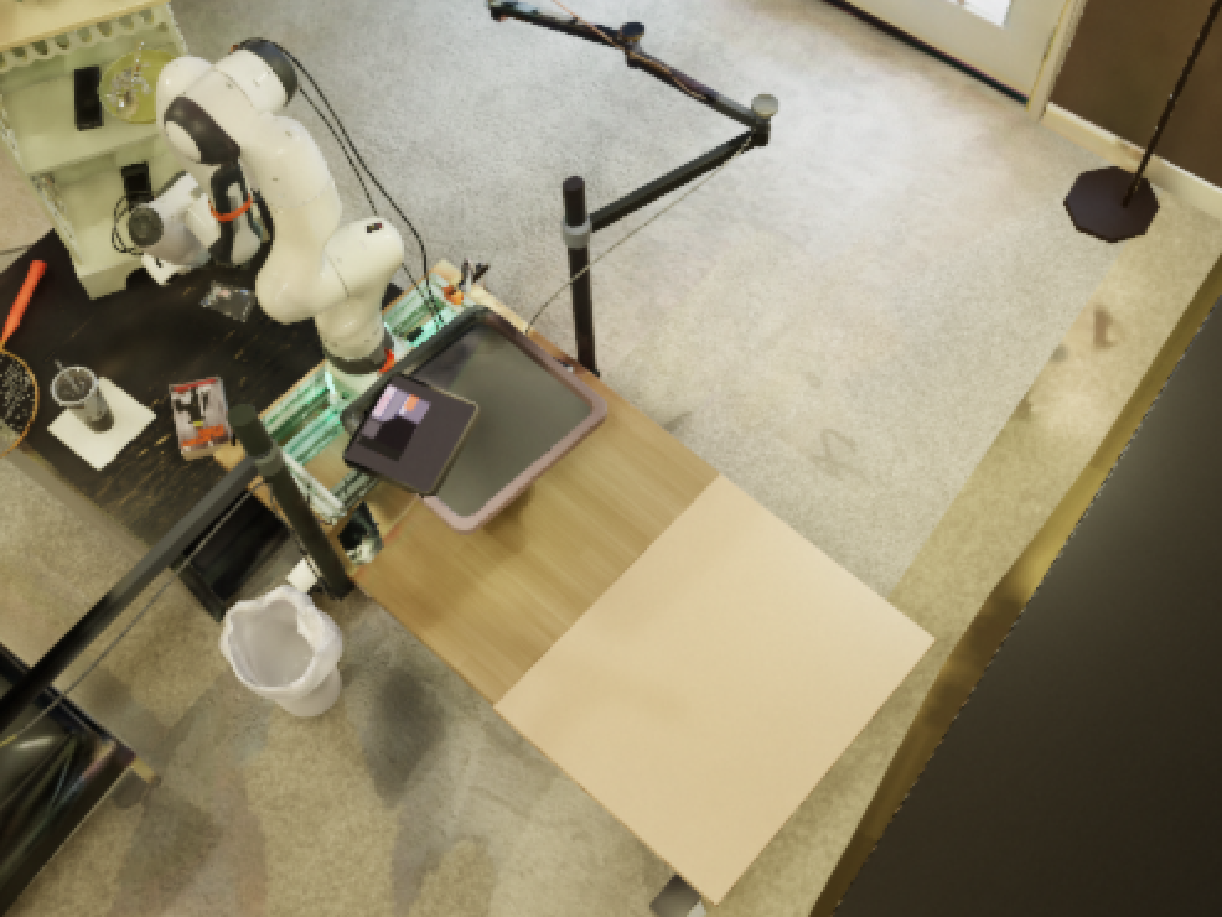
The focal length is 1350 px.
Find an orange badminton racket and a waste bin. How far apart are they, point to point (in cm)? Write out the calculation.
Orange badminton racket: at (13, 313), depth ≈ 300.8 cm
Waste bin: at (283, 645), depth ≈ 307.3 cm
Difference across the image ≈ 94.8 cm
Depth difference = 307.3 - 300.8 = 6.5 cm
Total distance = √(difference across the image² + depth difference²) = √(94.8² + 6.5²) = 95.0 cm
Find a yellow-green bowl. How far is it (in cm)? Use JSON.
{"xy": [120, 63], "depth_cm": 280.2}
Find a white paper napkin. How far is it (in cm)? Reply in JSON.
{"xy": [87, 447], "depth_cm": 289.6}
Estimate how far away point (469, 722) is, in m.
3.095
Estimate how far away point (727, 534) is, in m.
2.496
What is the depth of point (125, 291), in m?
3.067
